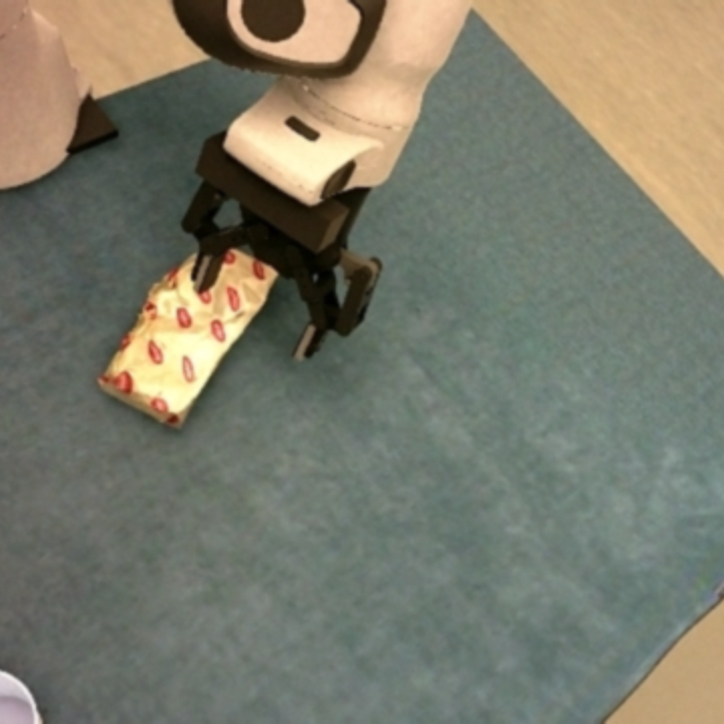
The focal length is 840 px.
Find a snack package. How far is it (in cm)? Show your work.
Pixel: (216, 318)
Edge pixels: (133, 406), (237, 251)
Apparent size = √((237 - 133)² + (406 - 251)²) = 187 px
True size ≈ 15.4 cm
Depth = focal length × true size / apparent size = 840 × 15.4 / 187 = 69.2 cm
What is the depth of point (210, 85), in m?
0.815
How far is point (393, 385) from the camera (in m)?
0.734
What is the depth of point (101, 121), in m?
0.755
